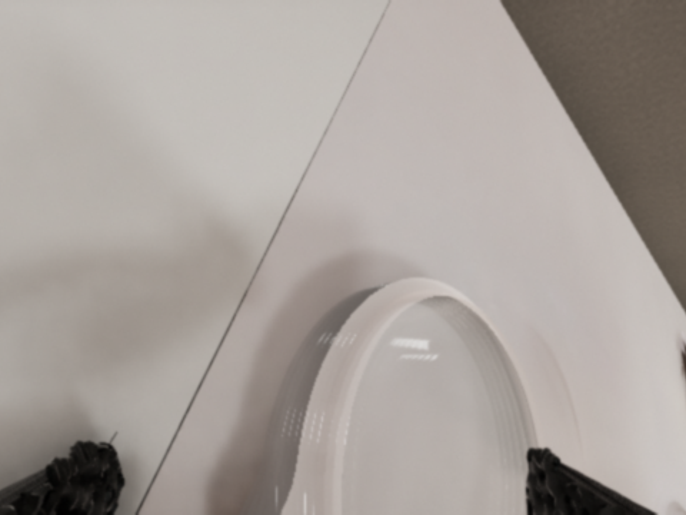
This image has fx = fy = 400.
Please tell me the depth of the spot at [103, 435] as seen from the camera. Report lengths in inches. Somewhere near 3.9 in.
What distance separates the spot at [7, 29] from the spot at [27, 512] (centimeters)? I'd say 12.0 cm.
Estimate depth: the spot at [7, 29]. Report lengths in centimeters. That's 10.5 cm.
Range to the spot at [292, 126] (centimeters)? Approximately 17.1 cm.
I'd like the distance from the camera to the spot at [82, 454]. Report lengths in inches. Around 3.0 in.
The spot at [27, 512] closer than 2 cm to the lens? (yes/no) No
